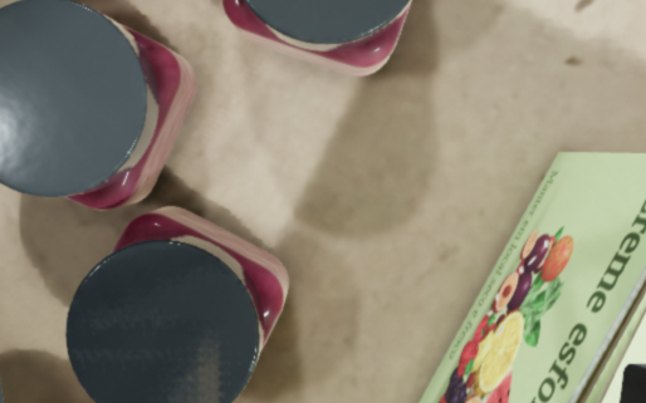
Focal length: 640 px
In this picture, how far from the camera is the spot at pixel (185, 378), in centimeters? ~28.2 centimeters.
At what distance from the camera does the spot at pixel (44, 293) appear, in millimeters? ~351 millimeters.
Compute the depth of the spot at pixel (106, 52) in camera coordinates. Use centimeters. ~27.0 centimeters.
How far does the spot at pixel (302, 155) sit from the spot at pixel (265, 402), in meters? ~0.137 meters.
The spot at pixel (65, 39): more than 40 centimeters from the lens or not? No.
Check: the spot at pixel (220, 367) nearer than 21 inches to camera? Yes.
